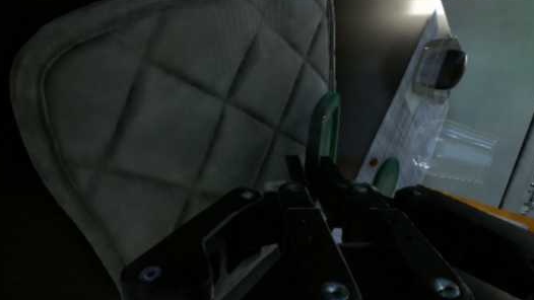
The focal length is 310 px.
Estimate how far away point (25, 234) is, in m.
0.136
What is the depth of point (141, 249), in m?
0.165
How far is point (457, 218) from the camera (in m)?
0.108
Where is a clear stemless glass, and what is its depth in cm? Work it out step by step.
Pixel: (428, 147)
Edges: (411, 138), (491, 164)
Size in pixels = sqrt((491 - 411)**2 + (164 - 138)**2) = 84 px
Real size ~ 12.5 cm
Depth = focal length * real size / size in pixels = 310 * 12.5 / 84 = 46.1 cm
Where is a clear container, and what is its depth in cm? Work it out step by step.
Pixel: (431, 72)
Edges: (426, 101), (445, 34)
Size in pixels = sqrt((445 - 426)**2 + (101 - 34)**2) = 70 px
Real size ~ 8.7 cm
Depth = focal length * real size / size in pixels = 310 * 8.7 / 70 = 38.5 cm
